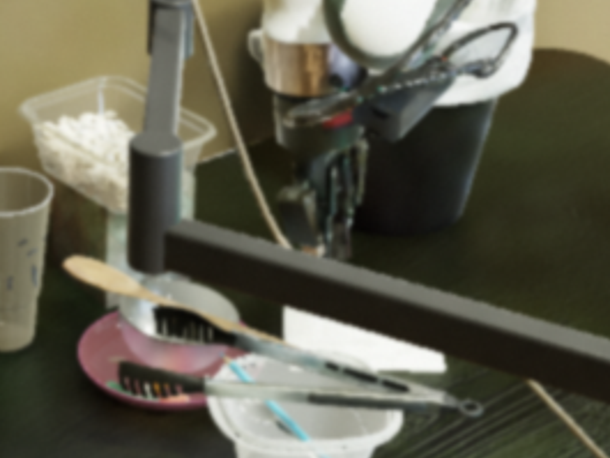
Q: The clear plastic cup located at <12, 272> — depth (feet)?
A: Approx. 6.1 feet.
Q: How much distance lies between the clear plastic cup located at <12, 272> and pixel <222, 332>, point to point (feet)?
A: Approx. 0.8 feet.
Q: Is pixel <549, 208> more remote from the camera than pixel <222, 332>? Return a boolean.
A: True
